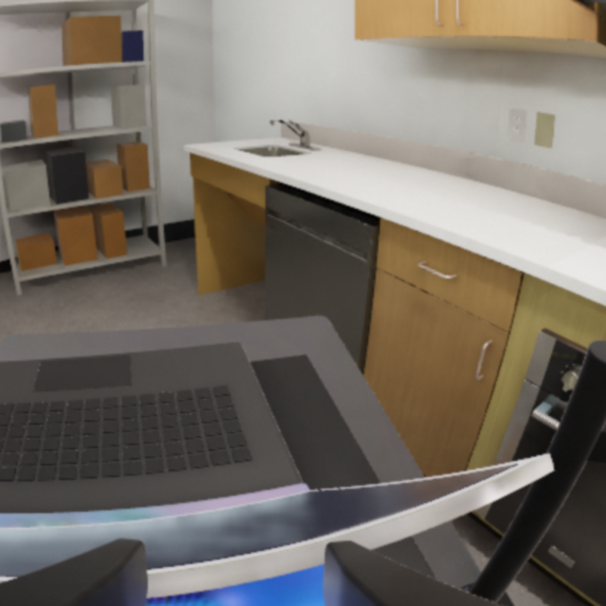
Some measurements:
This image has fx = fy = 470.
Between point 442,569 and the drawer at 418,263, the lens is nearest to point 442,569.
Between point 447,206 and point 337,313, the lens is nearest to point 447,206.
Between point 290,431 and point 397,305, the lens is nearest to point 290,431.
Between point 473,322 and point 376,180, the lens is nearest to point 473,322.
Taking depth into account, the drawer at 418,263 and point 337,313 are 0.40 m apart.
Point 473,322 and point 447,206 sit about 0.37 m from each other.
